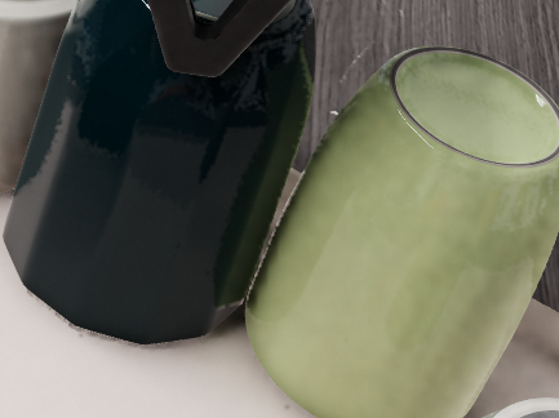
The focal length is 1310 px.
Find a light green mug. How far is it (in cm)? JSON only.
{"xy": [455, 241], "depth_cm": 36.2}
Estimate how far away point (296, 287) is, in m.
0.396
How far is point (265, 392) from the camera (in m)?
0.411
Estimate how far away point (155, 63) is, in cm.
36.0
